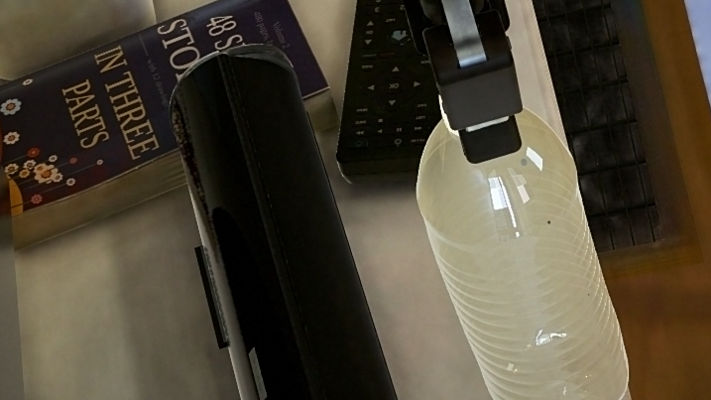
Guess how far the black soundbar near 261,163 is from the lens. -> 103.6 centimetres
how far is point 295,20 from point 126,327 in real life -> 20.1 centimetres
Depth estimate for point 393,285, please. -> 107.8 centimetres
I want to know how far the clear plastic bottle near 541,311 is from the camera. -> 87.0 centimetres
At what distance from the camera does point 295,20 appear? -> 117.9 centimetres
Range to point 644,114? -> 197.6 centimetres
